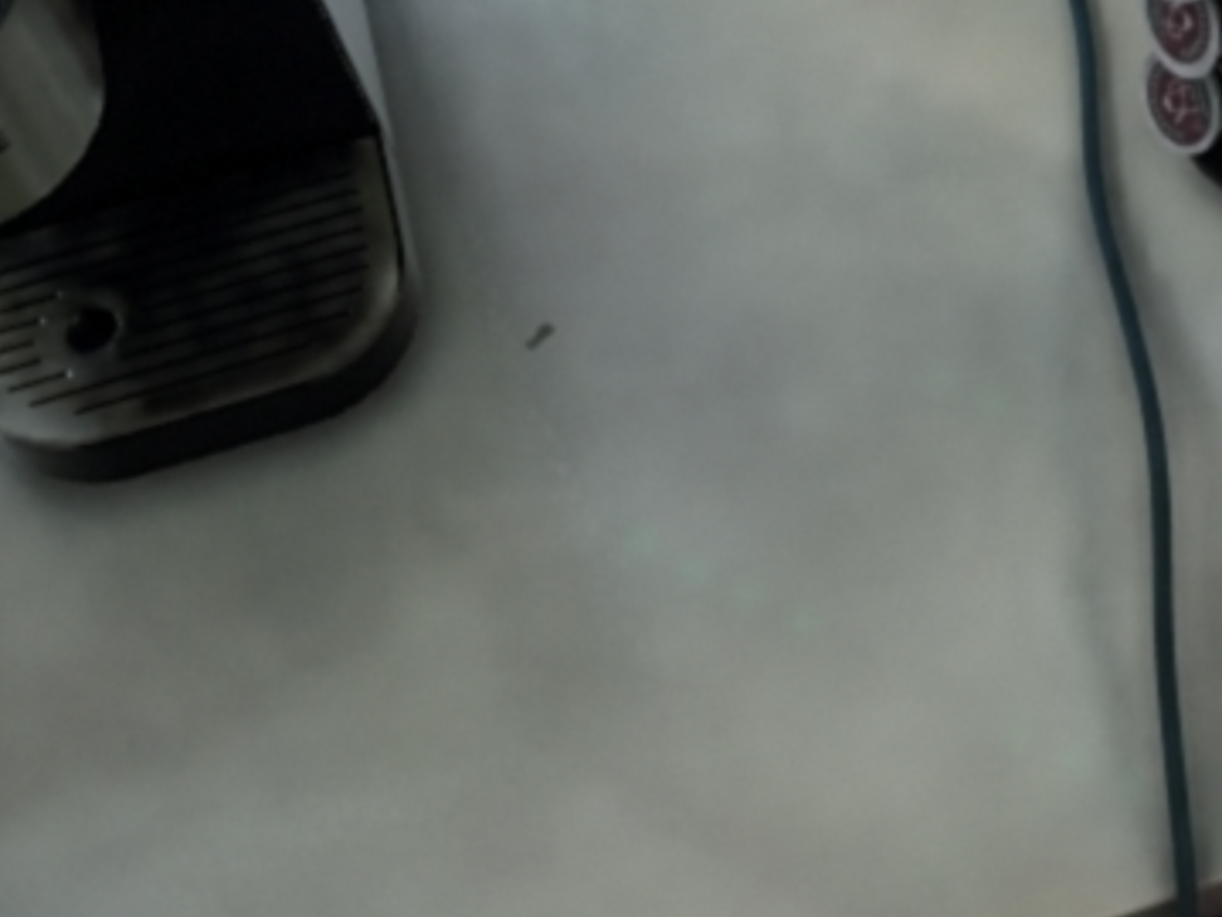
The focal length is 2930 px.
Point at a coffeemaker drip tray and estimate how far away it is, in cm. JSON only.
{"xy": [198, 331], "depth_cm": 129.9}
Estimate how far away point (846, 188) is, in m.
1.364
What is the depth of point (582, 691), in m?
1.229
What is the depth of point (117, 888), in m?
1.195
